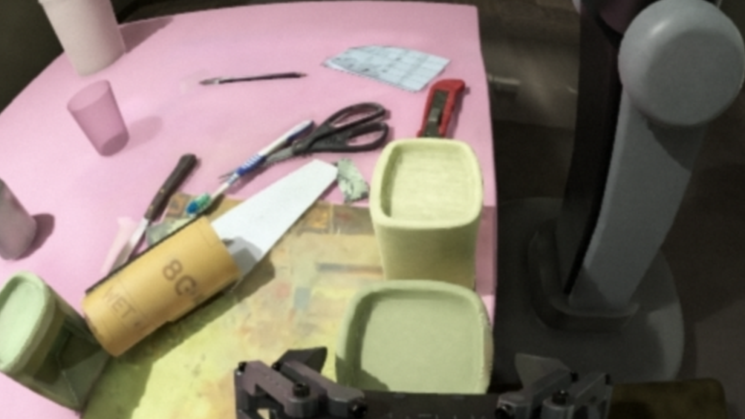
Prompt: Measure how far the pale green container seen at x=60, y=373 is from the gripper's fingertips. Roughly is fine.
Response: 31 centimeters

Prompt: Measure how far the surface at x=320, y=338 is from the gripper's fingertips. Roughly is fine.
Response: 11 centimeters

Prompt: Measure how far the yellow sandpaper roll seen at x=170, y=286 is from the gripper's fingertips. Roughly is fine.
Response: 20 centimeters

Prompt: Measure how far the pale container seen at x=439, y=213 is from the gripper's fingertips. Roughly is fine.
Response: 10 centimeters

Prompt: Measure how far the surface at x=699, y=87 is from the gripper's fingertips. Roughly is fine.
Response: 36 centimeters

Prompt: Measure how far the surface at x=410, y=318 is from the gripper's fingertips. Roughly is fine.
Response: 2 centimeters

